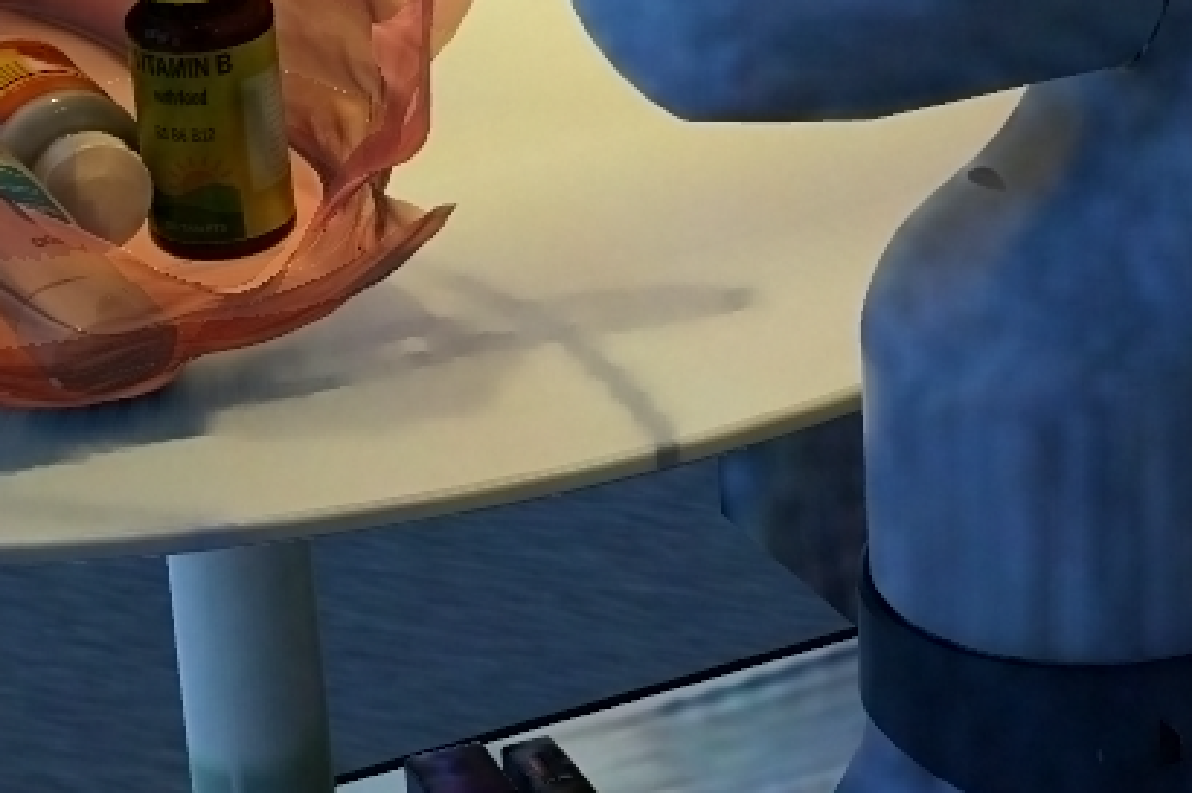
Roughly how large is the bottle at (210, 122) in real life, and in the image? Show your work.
Real span: about 8.8 cm
Opposite edges: (198, 3), (226, 261)
Apparent span = sqrt((226 - 198)^2 + (261 - 3)^2) = 260 px
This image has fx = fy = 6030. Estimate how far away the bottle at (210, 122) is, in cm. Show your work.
Depth = focal length * real span / apparent span = 6030 * 8.8 / 260 = 204.1 cm
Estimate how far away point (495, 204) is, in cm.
202.9
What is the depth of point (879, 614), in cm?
150.1
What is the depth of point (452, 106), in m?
2.11
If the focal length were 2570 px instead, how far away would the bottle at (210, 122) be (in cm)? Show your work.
Depth = focal length * real span / apparent span = 2570 * 8.8 / 260 = 87.0 cm
